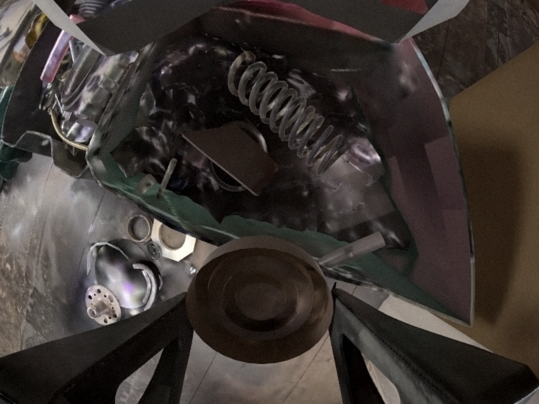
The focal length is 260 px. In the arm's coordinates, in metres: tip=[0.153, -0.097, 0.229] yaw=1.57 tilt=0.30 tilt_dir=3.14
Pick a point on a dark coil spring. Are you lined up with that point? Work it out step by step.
Dark coil spring: at (302, 117)
Where the gripper would land: (266, 231)
Offset right in the image ≈ 0.038 m
Offset up in the image ≈ 0.132 m
Image right, in the arm's axes = (cos(yaw), sin(yaw)) = (cos(1.57), sin(1.57)) = (0.001, 1.000)
Image up, in the arm's axes = (-sin(yaw), cos(yaw)) = (-1.000, 0.001)
Move = offset right × image right + offset up × image up = 0.038 × (0.001, 1.000) + 0.132 × (-1.000, 0.001) = (-0.132, 0.038) m
New position = tip + move = (0.153, -0.097) + (-0.132, 0.038) = (0.021, -0.059) m
Length of the move = √((-0.132)² + 0.038²) = 0.137 m
Lined up (within 0.02 m)? 0.137 ≥ 0.02, so no
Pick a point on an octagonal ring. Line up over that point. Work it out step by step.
Octagonal ring: at (171, 255)
Where the gripper would land: (266, 231)
Offset right in the image ≈ -0.178 m
Offset up in the image ≈ -0.057 m
Image right, in the arm's axes = (cos(yaw), sin(yaw)) = (cos(1.57), sin(1.57)) = (0.001, 1.000)
Image up, in the arm's axes = (-sin(yaw), cos(yaw)) = (-1.000, 0.001)
Move = offset right × image right + offset up × image up = -0.178 × (0.001, 1.000) + (-0.057) × (-1.000, 0.001) = (0.057, -0.178) m
New position = tip + move = (0.153, -0.097) + (0.057, -0.178) = (0.210, -0.275) m
Length of the move = √(0.057² + (-0.178)²) = 0.187 m
Lined up before the move (within 0.02 m)? 0.187 ≥ 0.02, so no
